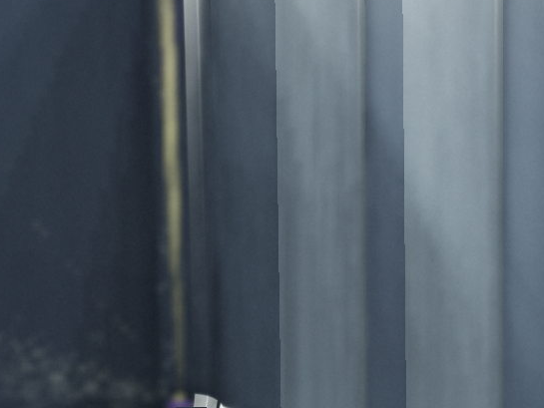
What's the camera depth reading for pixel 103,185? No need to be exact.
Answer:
about 0.47 metres
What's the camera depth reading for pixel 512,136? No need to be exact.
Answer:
about 0.41 metres
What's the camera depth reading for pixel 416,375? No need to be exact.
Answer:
about 0.43 metres
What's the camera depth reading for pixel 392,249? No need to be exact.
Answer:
about 0.43 metres
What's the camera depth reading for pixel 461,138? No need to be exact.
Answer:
about 0.41 metres
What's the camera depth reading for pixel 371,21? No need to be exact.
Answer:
about 0.43 metres
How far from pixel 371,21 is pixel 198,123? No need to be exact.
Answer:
about 0.04 metres
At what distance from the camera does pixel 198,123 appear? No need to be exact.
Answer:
about 0.47 metres
